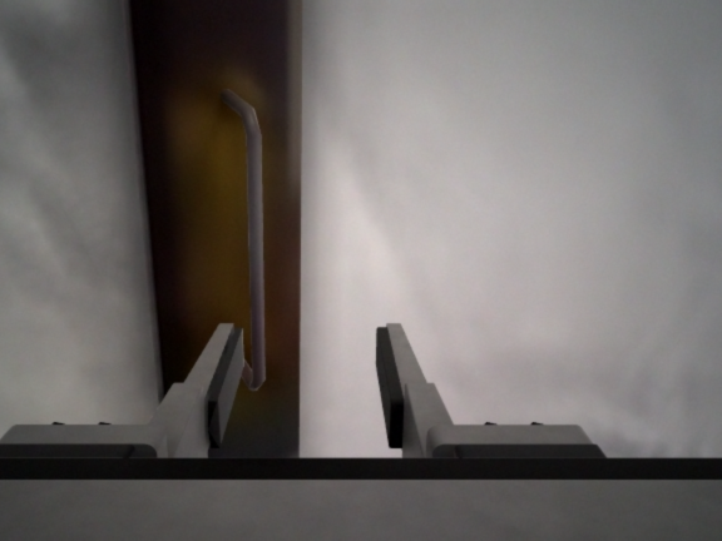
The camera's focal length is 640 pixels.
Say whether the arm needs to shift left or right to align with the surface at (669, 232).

right

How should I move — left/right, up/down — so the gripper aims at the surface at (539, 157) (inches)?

right 4.2in; up 1.5in

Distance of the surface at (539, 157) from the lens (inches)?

around 12.2in

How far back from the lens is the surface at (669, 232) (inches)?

around 14.4in

